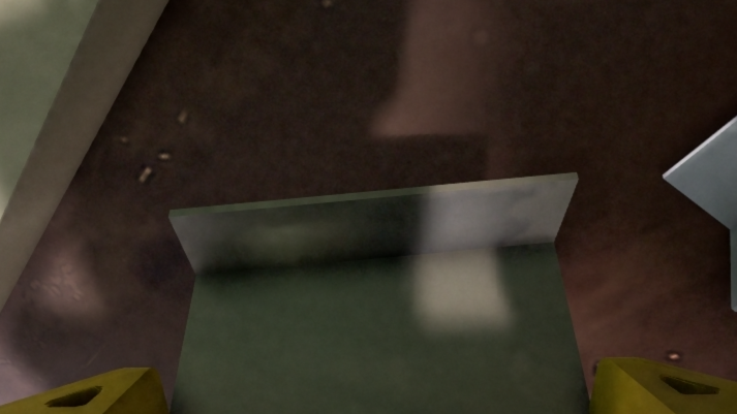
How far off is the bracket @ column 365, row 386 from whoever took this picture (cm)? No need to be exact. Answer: roughly 10 centimeters
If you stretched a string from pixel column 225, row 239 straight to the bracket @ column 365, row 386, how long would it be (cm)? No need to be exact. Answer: roughly 3 centimeters
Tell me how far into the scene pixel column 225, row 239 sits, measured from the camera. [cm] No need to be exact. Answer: roughly 11 centimeters
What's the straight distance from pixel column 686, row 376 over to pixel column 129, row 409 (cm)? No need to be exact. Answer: roughly 8 centimeters
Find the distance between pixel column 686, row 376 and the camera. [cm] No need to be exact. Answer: roughly 8 centimeters
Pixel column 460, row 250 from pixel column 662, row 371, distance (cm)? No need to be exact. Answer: roughly 4 centimeters
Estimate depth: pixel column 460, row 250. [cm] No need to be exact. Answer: roughly 12 centimeters
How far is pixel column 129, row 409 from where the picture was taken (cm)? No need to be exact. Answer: roughly 8 centimeters
